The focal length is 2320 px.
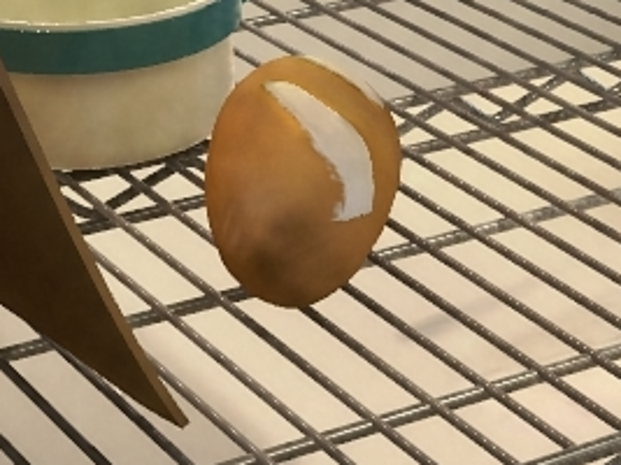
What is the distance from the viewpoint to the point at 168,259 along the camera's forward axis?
0.784 m

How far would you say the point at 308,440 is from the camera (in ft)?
2.215

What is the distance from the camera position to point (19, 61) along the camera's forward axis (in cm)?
82.5

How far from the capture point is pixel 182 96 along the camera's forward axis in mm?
851

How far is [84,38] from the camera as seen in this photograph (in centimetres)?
82.0

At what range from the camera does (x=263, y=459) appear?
2.177 feet

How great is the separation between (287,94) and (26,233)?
148 millimetres

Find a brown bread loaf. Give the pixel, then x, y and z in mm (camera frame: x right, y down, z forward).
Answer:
[270, 140], at (-13, -29, 739)

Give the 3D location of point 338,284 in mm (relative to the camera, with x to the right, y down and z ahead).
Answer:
(9, 16, 733)

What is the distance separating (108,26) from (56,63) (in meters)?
0.023

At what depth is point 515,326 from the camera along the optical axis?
2.319 metres

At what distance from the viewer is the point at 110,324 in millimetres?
635

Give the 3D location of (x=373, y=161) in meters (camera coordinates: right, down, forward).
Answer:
(0.020, -0.023, 0.750)
